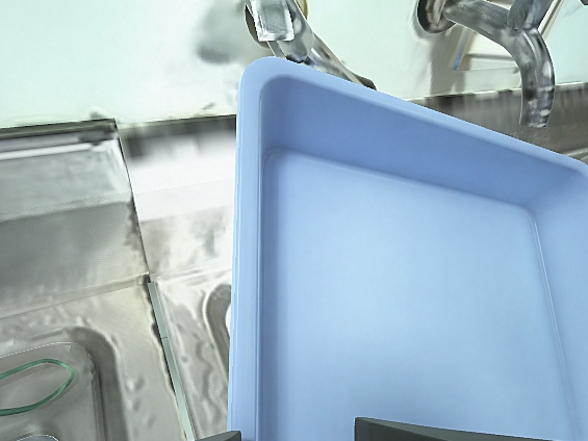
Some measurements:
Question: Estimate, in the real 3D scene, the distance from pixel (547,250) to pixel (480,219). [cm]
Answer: Approximately 4.7 centimetres.

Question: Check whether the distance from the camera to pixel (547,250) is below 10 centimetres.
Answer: No.

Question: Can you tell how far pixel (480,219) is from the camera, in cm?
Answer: Approximately 20.7 centimetres.

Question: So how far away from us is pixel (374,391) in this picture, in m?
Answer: Approximately 0.147 metres.

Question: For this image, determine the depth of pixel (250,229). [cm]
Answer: Approximately 11.4 centimetres.

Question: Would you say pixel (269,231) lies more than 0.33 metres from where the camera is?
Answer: No.

